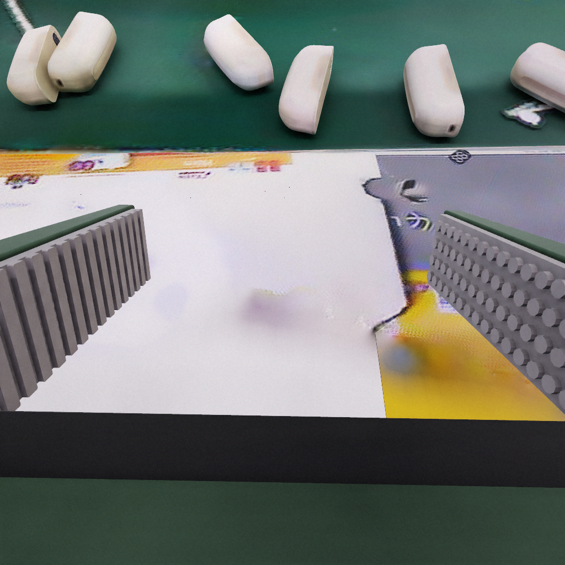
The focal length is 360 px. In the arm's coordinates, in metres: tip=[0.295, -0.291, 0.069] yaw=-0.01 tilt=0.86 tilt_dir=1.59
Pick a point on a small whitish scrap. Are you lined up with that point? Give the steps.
Small whitish scrap: at (524, 115)
Spot straight below the gripper: (289, 352)
Gap right in the image ≈ 0.229 m
Gap up in the image ≈ 0.245 m
Image right, in the arm's axes = (cos(yaw), sin(yaw)) = (cos(-0.01), sin(-0.01)) = (1.000, -0.010)
Image up, in the arm's axes = (-sin(yaw), cos(yaw)) = (0.010, 1.000)
Move = gap right × image right + gap up × image up = 0.229 × (1.000, -0.010) + 0.245 × (0.010, 1.000) = (0.231, 0.243) m
Target = tip + move = (0.295, -0.291) + (0.231, 0.243) = (0.526, -0.048) m
Distance to move = √(0.231² + 0.243²) = 0.335 m
Lined up (within 0.02 m)? 0.335 ≥ 0.02, so no
